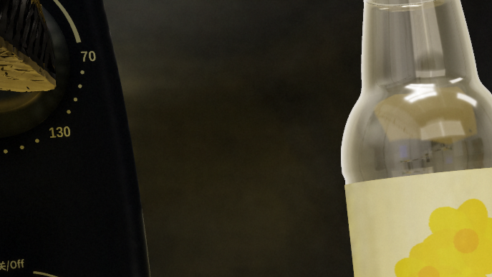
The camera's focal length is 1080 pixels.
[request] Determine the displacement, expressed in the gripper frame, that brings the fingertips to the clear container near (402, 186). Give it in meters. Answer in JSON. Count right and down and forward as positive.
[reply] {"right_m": 0.046, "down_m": -0.021, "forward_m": 0.178}
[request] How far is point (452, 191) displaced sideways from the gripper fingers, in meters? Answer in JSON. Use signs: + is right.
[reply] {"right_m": 0.063}
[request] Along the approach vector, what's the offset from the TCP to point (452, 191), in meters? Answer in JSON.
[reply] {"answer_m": 0.179}
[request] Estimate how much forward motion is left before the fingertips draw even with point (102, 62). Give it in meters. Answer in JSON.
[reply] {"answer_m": 0.065}
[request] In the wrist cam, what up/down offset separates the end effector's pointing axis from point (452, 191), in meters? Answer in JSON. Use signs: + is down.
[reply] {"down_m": -0.019}
